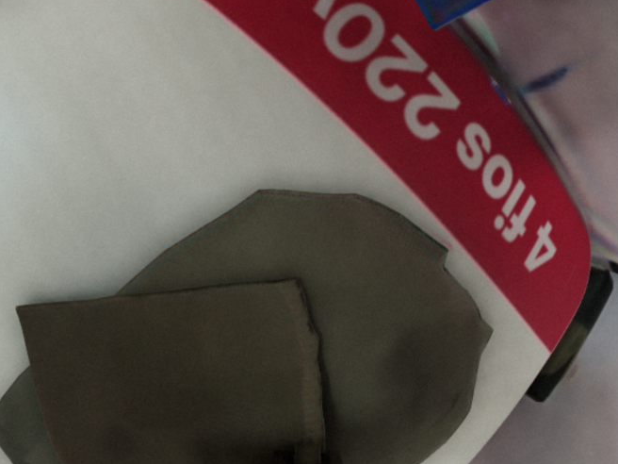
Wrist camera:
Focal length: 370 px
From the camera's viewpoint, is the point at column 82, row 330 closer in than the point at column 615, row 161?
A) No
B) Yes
B

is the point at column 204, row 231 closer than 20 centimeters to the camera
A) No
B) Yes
B

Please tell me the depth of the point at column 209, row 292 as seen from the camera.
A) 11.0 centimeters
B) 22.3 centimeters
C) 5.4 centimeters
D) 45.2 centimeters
A

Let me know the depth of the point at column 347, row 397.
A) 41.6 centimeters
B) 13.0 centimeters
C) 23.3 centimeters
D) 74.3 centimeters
B

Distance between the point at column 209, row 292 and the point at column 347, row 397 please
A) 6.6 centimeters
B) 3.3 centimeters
A

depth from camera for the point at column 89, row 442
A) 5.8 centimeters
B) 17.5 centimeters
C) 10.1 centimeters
C

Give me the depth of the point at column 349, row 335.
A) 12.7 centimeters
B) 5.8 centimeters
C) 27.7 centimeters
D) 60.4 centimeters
A

